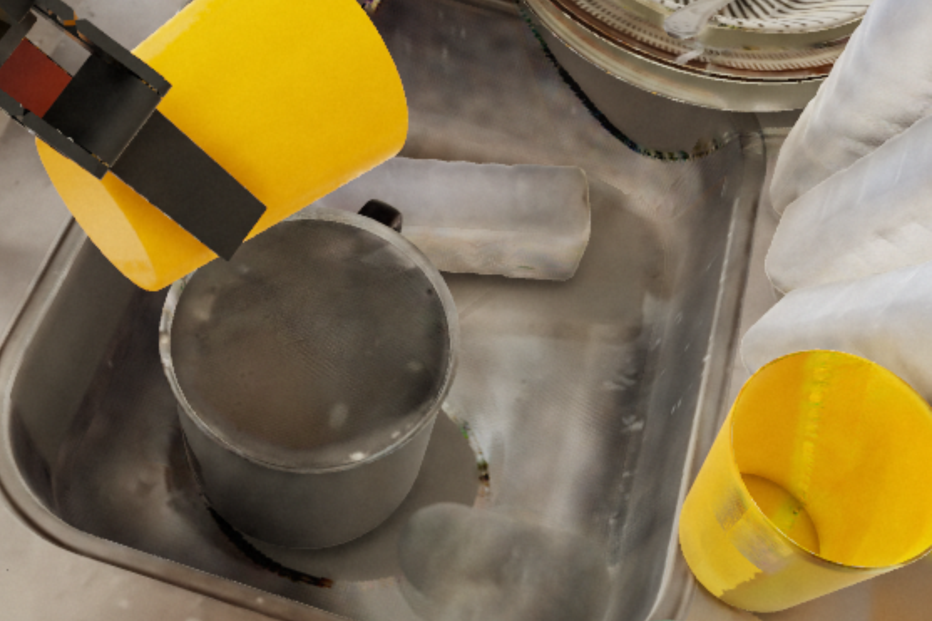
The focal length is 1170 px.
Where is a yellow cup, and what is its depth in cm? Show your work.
Position in the image: (834, 434)
Edge pixels: (805, 349), (805, 600)
Size in the image = 600 - 349 = 251 px
Physical size: about 10.3 cm
Distance = focal length * physical size / size in the image = 1170 * 10.3 / 251 = 48.0 cm
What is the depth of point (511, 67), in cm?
73.8
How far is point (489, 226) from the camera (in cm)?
70.5
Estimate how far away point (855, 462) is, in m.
0.518
